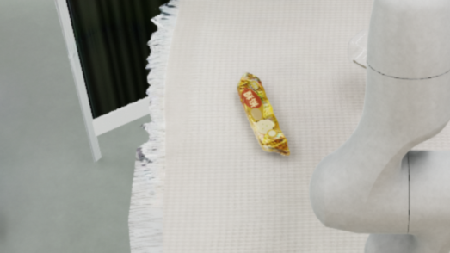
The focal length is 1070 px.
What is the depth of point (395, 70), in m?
1.279
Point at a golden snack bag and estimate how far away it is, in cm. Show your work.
Pixel: (275, 140)
Endpoints: (249, 122), (272, 111)
Size in the image = √((272 − 249)² + (122 − 111)²) = 25 px
Physical size ≈ 4.6 cm
Depth = focal length × physical size ÷ size in the image = 1070 × 4.6 ÷ 25 = 196.9 cm
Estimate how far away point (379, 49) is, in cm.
128.5
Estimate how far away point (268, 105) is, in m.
1.994
